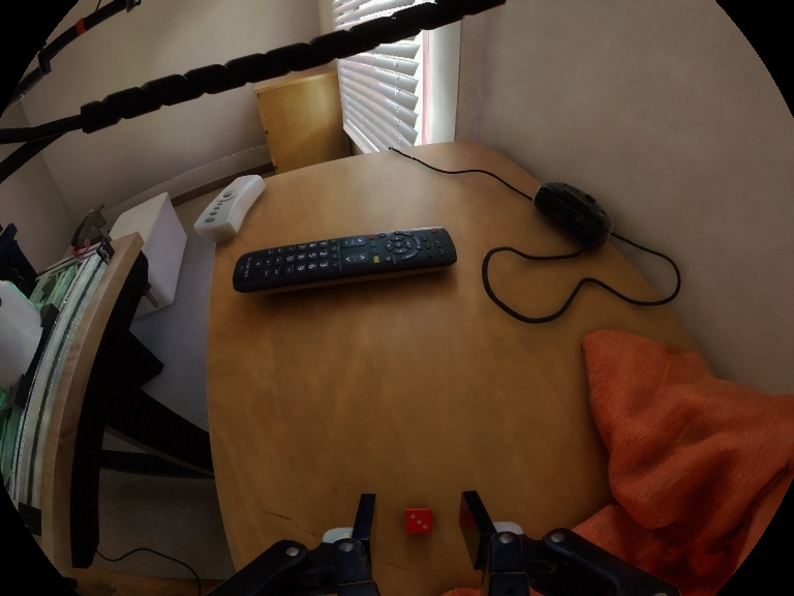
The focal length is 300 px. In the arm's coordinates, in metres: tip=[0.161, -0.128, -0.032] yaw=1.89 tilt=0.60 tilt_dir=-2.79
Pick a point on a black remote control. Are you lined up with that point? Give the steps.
Black remote control: pixel (393, 258)
Spot straight below the gripper: (415, 507)
Offset right in the image: about -0.013 m
Offset up in the image: about 0.198 m
Image right, in the arm's axes = (cos(yaw), sin(yaw)) = (cos(1.89), sin(1.89)) = (-0.314, 0.949)
Image up, in the arm's axes = (-sin(yaw), cos(yaw)) = (-0.949, -0.314)
Move = offset right * image right + offset up * image up = -0.013 * (-0.314, 0.949) + 0.198 * (-0.949, -0.314) = (-0.184, -0.075) m
Goal = tip + move = (0.161, -0.128) + (-0.184, -0.075) = (-0.023, -0.203) m
Length of the move = sqrt((-0.184)^2 + (-0.075)^2) = 0.199 m
Lined up (within 0.02 m)? 0.199 >= 0.02, so no
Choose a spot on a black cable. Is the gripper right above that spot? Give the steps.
Black cable: pixel (487, 287)
Spot straight below the gripper: (415, 507)
Offset right in the image: about 0.063 m
Offset up in the image: about 0.157 m
Image right, in the arm's axes = (cos(yaw), sin(yaw)) = (cos(1.89), sin(1.89)) = (-0.314, 0.949)
Image up, in the arm's axes = (-sin(yaw), cos(yaw)) = (-0.949, -0.314)
Move = offset right * image right + offset up * image up = 0.063 * (-0.314, 0.949) + 0.157 * (-0.949, -0.314) = (-0.169, 0.010) m
Goal = tip + move = (0.161, -0.128) + (-0.169, 0.010) = (-0.008, -0.118) m
Length of the move = sqrt((-0.169)^2 + 0.010^2) = 0.169 m
Lined up (within 0.02 m)? 0.169 >= 0.02, so no
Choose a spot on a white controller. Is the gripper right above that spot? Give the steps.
White controller: pixel (241, 190)
Spot straight below the gripper: (415, 507)
Offset right in the image: about -0.221 m
Offset up in the image: about 0.338 m
Image right, in the arm's axes = (cos(yaw), sin(yaw)) = (cos(1.89), sin(1.89)) = (-0.314, 0.949)
Image up, in the arm's axes = (-sin(yaw), cos(yaw)) = (-0.949, -0.314)
Move = offset right * image right + offset up * image up = -0.221 * (-0.314, 0.949) + 0.338 * (-0.949, -0.314) = (-0.251, -0.316) m
Goal = tip + move = (0.161, -0.128) + (-0.251, -0.316) = (-0.090, -0.444) m
Length of the move = sqrt((-0.251)^2 + (-0.316)^2) = 0.404 m
Lined up (within 0.02 m)? 0.404 >= 0.02, so no
